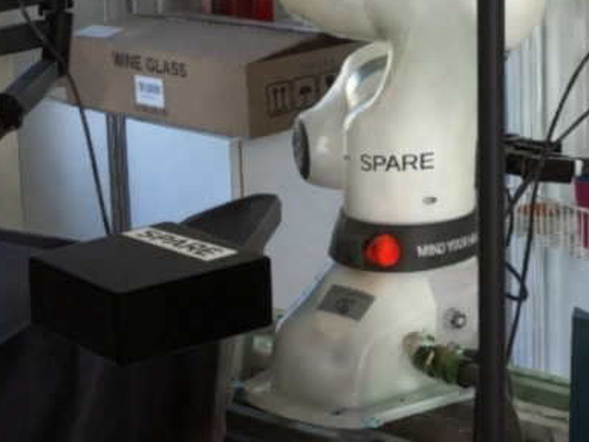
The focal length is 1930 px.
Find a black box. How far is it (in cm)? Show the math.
Position in the image: (109, 291)
Edges: (32, 322), (270, 262)
Apparent size = √((270 − 32)² + (322 − 262)²) = 245 px
True size ≈ 17.0 cm
Depth = focal length × true size ÷ apparent size = 1930 × 17.0 ÷ 245 = 133.9 cm
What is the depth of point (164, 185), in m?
3.017
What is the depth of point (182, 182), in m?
2.981
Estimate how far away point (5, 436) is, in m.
1.313
